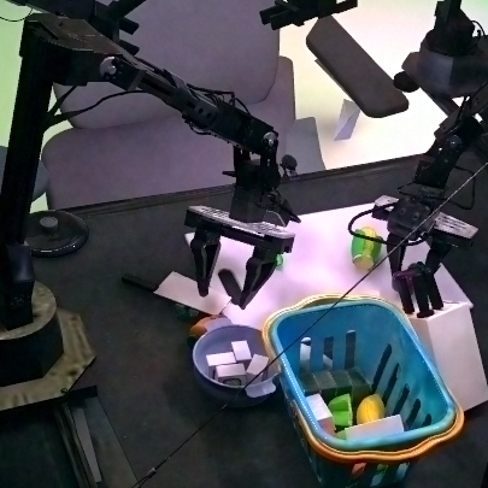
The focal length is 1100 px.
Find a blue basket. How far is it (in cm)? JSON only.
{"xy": [382, 317], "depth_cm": 142.8}
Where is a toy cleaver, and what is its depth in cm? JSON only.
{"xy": [174, 283], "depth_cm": 160.6}
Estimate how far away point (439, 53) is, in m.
2.039
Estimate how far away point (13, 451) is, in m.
1.357
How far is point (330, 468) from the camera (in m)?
1.300
